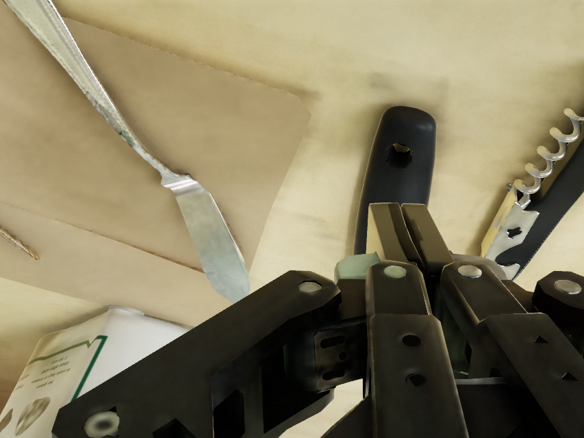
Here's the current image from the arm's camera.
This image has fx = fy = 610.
[request] Please verify whether the lens is less than 0.5 m from pixel x=31, y=38. Answer yes or no.
[reply] yes
[request] Between pixel x=316, y=71 and the silver butter knife seen at x=226, y=254, what's closest to the camera?
[reply] Pixel x=316, y=71.
[request] Which is closer: pixel x=389, y=393, the black corkscrew seen at x=507, y=230?
[reply] I'd say pixel x=389, y=393.
[request] How much more distant from the viewpoint is pixel x=98, y=181 than pixel x=15, y=27 (m)?
[reply] Pixel x=98, y=181 is farther by 0.064 m.
[request] How far off is pixel x=372, y=151 from whoever took this picture (m)?
[reply] Somewhere near 0.223 m.
[request] More than 0.5 m between the camera and pixel x=199, y=46? Answer yes or no.
[reply] no
[request] From the black corkscrew seen at x=507, y=230, how far is the silver butter knife seen at x=226, y=254 (m)?
[reply] Looks like 0.124 m.
